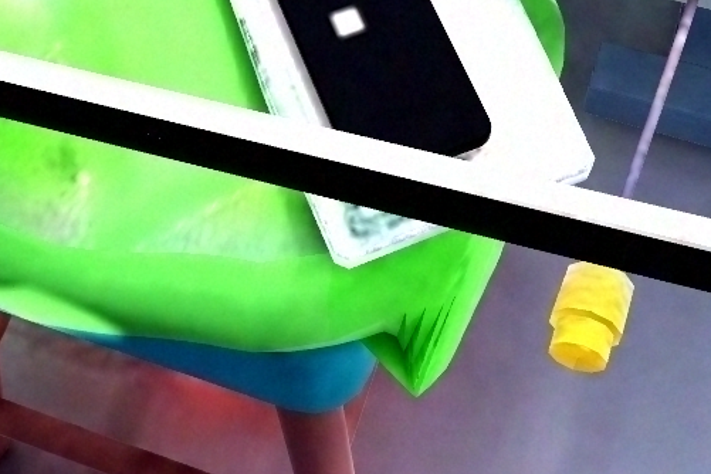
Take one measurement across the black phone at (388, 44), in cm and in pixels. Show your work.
Physical span ≈ 7.9 cm
Edges: (311, 78), (441, 22)
Span in pixels = √((441 − 311)² + (78 − 22)²) = 142 px
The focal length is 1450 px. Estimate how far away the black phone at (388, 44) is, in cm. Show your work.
Depth = focal length × physical span ÷ span in pixels = 1450 × 7.9 ÷ 142 = 80.7 cm
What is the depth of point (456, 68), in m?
0.779
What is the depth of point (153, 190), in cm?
79.5
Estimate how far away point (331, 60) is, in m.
0.788
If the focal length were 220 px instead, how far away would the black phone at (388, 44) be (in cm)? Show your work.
Depth = focal length × physical span ÷ span in pixels = 220 × 7.9 ÷ 142 = 12.2 cm
